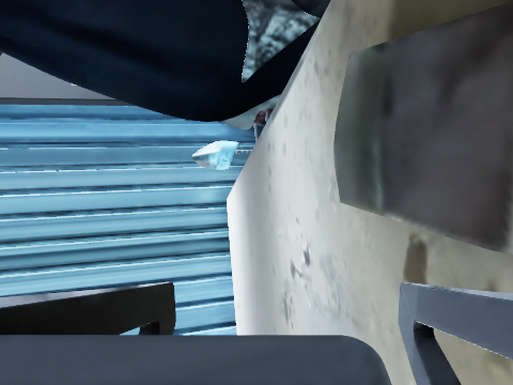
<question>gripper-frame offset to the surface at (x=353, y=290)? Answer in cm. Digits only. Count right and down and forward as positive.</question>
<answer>5.4, 8.4, 18.5</answer>
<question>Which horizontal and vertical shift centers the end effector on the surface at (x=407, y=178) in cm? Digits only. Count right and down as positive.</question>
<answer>6.1, -2.9</answer>
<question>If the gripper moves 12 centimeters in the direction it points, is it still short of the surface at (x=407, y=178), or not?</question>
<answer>no</answer>
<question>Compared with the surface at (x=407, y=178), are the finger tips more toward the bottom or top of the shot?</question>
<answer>bottom</answer>
